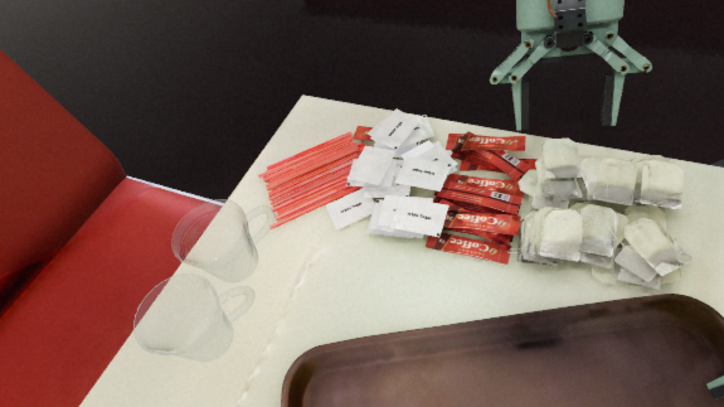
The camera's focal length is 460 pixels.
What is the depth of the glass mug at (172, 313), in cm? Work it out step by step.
Real size ≈ 9.4 cm
Opposite edges: (139, 305), (232, 328)
Size in the image = √((232 − 139)² + (328 − 305)²) = 96 px
Depth = focal length × real size ÷ size in the image = 460 × 9.4 ÷ 96 = 45.0 cm
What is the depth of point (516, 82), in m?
0.484
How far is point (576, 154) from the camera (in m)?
0.527
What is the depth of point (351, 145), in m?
0.640
